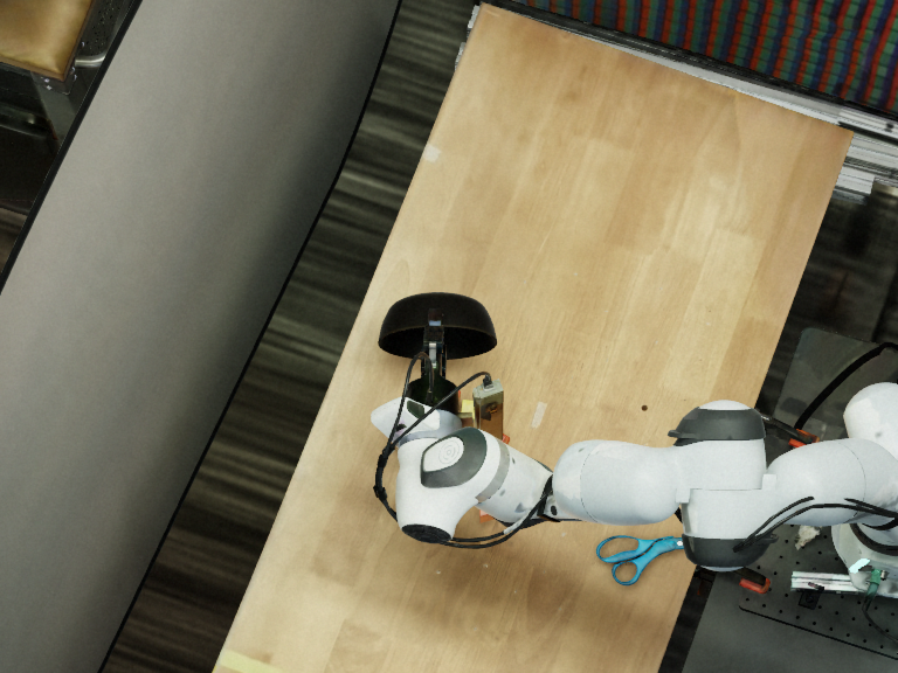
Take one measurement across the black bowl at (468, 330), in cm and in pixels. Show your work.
True size ≈ 16.1 cm
Edges: (381, 325), (493, 325)
Size in the image = 493 - 381 = 112 px
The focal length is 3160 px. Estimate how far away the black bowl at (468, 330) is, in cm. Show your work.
Depth = focal length · true size / size in the image = 3160 · 16.1 / 112 = 454.3 cm
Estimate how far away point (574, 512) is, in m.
4.104
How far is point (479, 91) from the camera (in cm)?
484.3
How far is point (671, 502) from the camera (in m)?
4.031
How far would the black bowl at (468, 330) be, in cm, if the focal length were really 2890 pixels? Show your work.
Depth = focal length · true size / size in the image = 2890 · 16.1 / 112 = 415.4 cm
